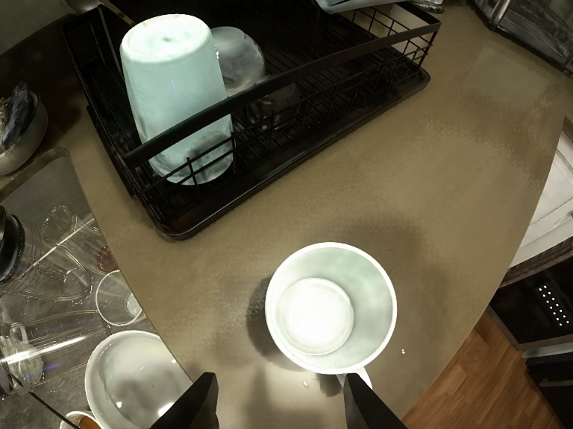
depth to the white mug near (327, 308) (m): 0.247
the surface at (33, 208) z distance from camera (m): 0.340
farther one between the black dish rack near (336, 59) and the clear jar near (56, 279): clear jar
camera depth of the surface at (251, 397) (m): 0.213
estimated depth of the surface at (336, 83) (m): 0.273
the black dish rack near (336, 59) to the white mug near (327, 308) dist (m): 0.221
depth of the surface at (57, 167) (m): 0.335
